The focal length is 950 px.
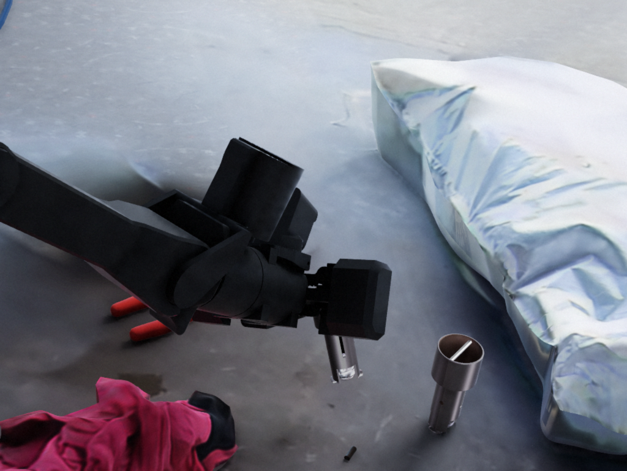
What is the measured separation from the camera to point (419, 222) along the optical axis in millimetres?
1217

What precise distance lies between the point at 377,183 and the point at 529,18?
31.72 inches

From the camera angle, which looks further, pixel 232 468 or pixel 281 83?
pixel 281 83

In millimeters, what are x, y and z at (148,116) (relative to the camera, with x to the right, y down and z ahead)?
(-240, -172, 1381)

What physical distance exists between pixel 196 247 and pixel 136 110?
804 millimetres

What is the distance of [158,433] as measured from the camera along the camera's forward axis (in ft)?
2.577

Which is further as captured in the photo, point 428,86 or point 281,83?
point 281,83

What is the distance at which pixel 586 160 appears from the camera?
108.8 centimetres

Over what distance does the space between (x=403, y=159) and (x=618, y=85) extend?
348mm

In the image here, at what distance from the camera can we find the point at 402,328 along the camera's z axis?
3.395ft

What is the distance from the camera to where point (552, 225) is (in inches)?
39.46

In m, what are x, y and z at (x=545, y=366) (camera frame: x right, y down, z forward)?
(0.225, 0.127, 0.923)

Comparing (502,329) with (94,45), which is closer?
(502,329)

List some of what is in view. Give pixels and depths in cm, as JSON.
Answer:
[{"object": "red pliers", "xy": [146, 333], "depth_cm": 96.4}]

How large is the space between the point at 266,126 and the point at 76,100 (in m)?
0.285

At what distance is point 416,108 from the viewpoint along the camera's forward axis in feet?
4.174

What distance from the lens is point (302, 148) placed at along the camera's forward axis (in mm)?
1341

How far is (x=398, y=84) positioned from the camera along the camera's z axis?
4.258 feet
